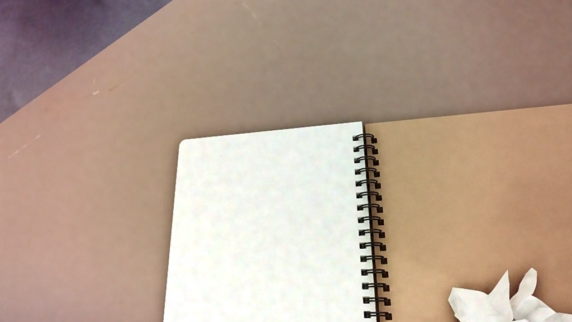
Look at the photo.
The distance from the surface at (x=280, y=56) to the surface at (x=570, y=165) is 0.22 m.
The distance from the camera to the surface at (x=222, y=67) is 0.38 m.
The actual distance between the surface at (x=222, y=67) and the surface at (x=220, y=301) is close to 0.19 m.
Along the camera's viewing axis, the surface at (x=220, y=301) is 0.30 m out.
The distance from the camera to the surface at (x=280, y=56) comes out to 0.37 m.
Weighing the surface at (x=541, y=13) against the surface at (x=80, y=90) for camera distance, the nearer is the surface at (x=541, y=13).
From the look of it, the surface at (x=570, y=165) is 0.28 m from the camera.
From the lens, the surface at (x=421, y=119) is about 0.32 m away.
